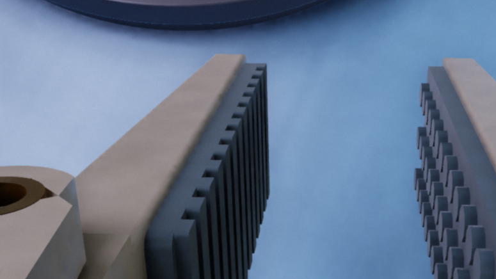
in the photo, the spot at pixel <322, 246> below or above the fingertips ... below
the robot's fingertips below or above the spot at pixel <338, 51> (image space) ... below
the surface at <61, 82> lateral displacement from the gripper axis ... 5.6 centimetres to the left
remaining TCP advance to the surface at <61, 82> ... 4.6 centimetres
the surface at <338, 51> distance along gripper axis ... 5.5 centimetres
